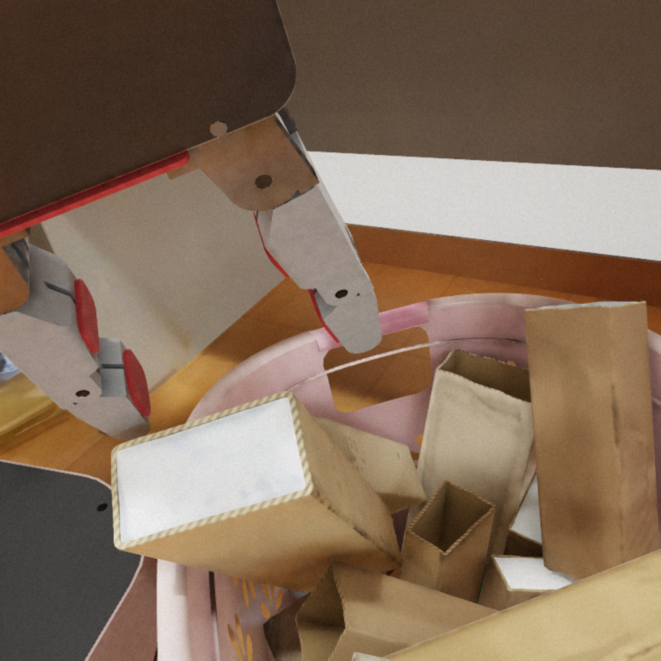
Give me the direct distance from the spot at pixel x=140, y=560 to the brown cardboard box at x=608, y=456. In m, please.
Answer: 0.44 m
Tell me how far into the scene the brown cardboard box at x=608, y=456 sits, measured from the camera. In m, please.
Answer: 0.41 m
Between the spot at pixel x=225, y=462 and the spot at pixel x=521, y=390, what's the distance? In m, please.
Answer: 0.34 m
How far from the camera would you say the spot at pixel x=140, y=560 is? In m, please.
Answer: 0.59 m
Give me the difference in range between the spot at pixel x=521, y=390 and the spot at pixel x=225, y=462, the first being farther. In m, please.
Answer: 0.26 m
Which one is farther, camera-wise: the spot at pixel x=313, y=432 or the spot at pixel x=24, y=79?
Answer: The spot at pixel x=313, y=432
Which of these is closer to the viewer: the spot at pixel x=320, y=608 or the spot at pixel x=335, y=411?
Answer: The spot at pixel x=320, y=608
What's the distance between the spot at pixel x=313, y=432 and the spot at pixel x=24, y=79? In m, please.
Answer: 0.20 m
